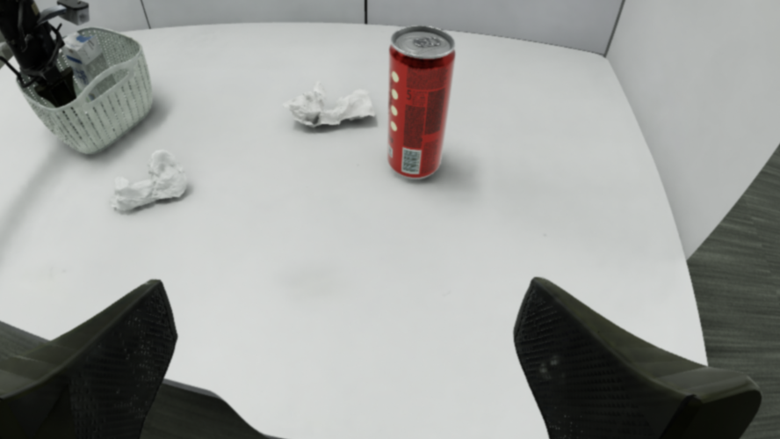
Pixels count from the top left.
With 420 millimeters more along my pointing direction, would I still be short of the red drink can at pixel (429, 92)? (Y/N)
Answer: N.
Estimate the sideways and vertical offset of the red drink can at pixel (429, 92) from the gripper's line of sight.
Answer: 66 millimeters to the right and 28 millimeters up should do it.
how much the gripper must go left-right, up-down and front-back for touching the spot at pixel (638, 307)?
Answer: 268 millimeters to the right, 140 millimeters down and 185 millimeters forward to reach the spot at pixel (638, 307).
Before approaching the spot at pixel (731, 83), how far must I move horizontally and vertically to be lined up?
Answer: Correction is 366 millimeters to the right and 75 millimeters up.
Compute the depth of the white crumpled tissue at pixel (354, 106) in camera coordinates.
Answer: Approximately 490 millimeters.
